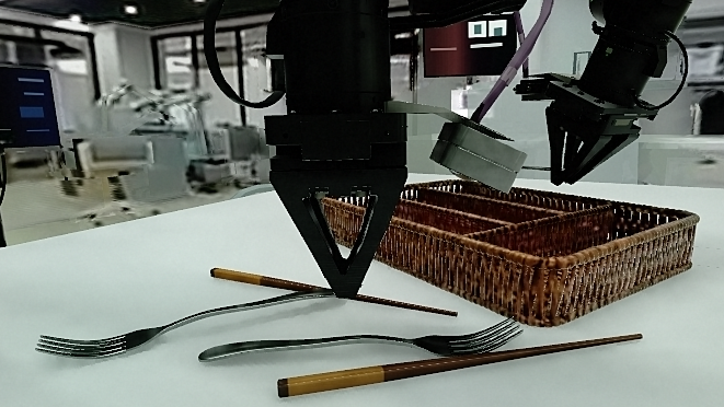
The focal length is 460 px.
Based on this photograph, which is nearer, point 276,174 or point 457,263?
point 276,174

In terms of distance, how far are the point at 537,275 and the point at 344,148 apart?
0.565 feet

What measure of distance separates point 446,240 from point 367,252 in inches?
5.32

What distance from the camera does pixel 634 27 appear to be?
1.271ft

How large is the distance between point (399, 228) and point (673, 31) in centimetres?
29.2

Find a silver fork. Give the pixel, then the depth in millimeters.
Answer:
[446,347], 278 millimeters

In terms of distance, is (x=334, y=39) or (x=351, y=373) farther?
(x=351, y=373)

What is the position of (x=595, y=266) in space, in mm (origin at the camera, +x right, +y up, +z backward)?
(166, -45, -317)

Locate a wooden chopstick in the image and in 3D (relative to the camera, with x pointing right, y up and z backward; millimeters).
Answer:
(371, 375), at (5, -93, -243)

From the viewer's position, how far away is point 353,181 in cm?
22.6

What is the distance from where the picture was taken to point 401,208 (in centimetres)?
54.9

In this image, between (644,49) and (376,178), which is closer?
(376,178)

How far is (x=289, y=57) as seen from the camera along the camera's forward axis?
0.766 feet

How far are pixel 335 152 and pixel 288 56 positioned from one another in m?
0.06

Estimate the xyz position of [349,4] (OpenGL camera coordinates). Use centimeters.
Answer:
(-0.6, 9.4, -21.9)

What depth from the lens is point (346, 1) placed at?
0.22m

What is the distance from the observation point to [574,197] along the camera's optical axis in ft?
1.70

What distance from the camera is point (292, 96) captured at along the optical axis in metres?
0.24

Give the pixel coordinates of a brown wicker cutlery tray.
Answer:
(566, 276)

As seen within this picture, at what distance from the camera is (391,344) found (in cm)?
27.6
